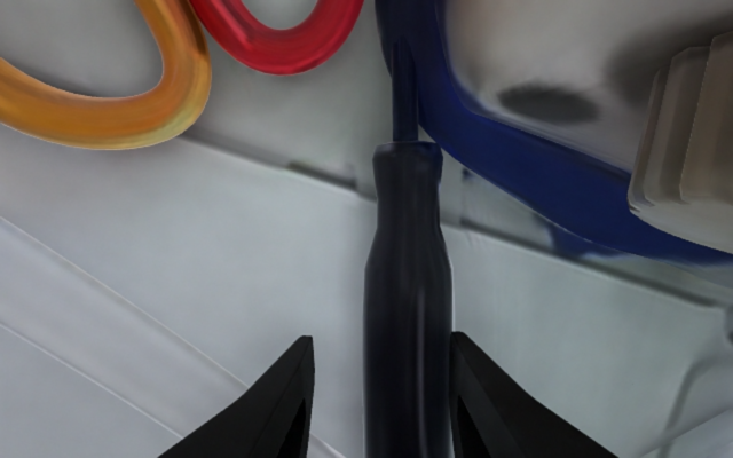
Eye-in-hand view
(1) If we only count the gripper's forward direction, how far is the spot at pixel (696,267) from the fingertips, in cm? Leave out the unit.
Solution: 4.2
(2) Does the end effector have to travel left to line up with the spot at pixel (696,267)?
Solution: no
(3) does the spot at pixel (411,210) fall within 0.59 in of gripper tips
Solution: no
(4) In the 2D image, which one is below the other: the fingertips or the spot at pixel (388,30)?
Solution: the fingertips
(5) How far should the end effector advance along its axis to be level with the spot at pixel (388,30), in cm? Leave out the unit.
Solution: 3.3
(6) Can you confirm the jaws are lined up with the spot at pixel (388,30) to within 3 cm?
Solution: no
